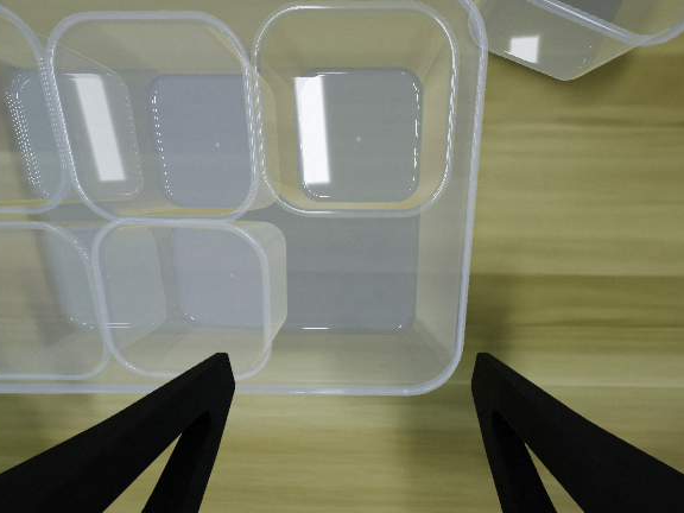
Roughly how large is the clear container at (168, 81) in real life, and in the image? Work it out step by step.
Actual span ≈ 8.9 cm
Edges: (59, 133), (254, 100)
Span in the image = √((254 − 59)² + (133 − 100)²) = 198 px
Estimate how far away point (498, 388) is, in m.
0.07
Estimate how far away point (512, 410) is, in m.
0.07
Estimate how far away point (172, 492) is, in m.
0.07
